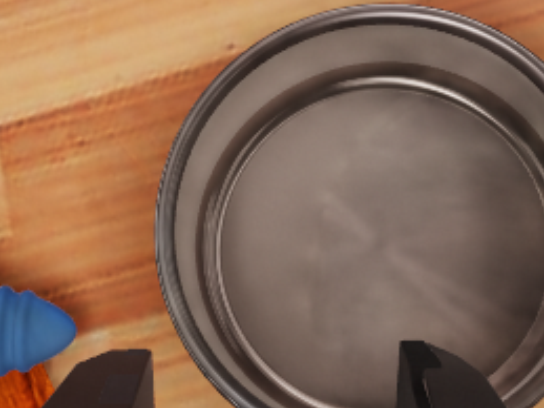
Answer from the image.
From where this photo was taken, how far away is the silver metal pan located at (x=307, y=175)? Use mm.
Answer: 234
From where this photo was taken, how far away is the point at (x=103, y=200)? Use mm.
Answer: 242
From where this photo was taken, how far away is the point at (x=406, y=383)? Use mm.
Answer: 159
From where this photo was taken, how far away is the point at (x=150, y=175)? Use mm.
Answer: 242
